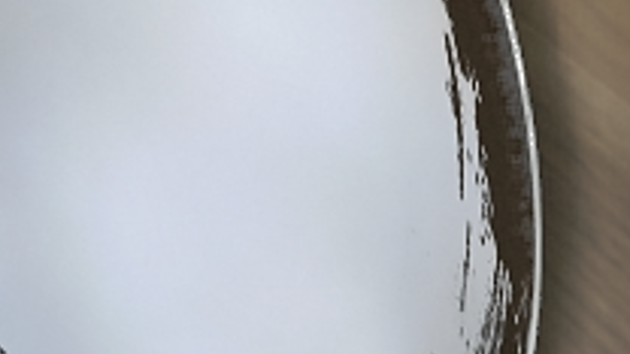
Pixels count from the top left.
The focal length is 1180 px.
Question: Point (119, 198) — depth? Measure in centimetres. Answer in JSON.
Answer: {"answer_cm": 29.4}

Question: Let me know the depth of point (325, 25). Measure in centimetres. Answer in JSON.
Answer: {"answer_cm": 23.1}

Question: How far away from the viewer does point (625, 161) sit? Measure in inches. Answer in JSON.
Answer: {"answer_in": 7.7}

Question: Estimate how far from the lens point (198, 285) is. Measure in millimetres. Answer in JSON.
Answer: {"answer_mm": 283}

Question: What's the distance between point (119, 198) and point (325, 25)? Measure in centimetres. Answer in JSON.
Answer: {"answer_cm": 8.8}

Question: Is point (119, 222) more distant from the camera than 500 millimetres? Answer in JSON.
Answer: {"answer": false}

